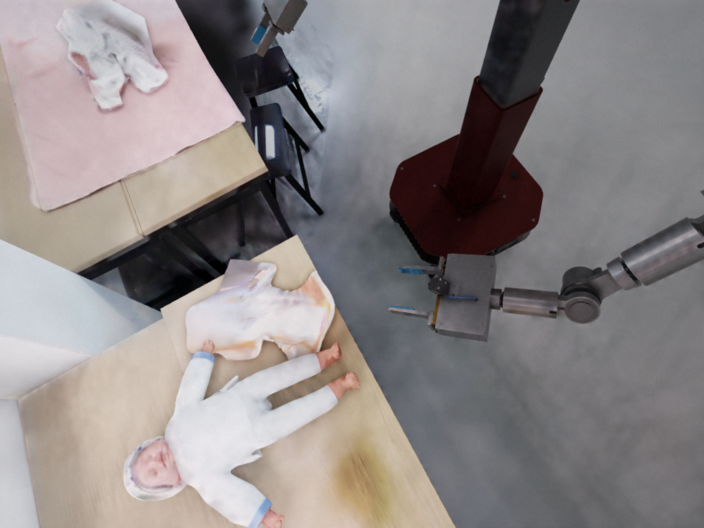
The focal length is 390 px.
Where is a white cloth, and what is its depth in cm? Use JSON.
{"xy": [267, 315], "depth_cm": 95.9}
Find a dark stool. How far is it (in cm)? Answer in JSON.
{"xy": [278, 169], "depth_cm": 152.7}
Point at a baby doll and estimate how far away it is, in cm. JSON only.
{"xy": [196, 437], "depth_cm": 77.9}
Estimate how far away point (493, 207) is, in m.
1.508
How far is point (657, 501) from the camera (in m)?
1.382
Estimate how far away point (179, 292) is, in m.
1.832
